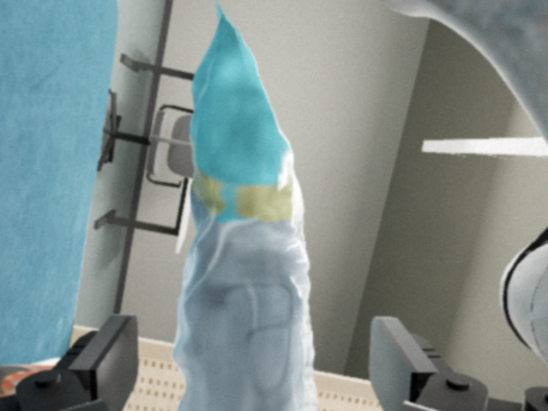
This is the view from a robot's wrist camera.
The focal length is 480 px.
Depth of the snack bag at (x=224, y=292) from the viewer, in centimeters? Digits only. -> 14
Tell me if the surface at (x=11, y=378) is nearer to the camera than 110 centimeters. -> yes
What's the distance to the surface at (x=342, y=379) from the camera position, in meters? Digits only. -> 1.01
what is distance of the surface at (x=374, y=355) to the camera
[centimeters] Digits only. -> 14
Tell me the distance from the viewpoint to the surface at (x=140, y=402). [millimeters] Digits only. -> 977
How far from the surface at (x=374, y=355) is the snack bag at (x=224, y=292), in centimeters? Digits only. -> 5
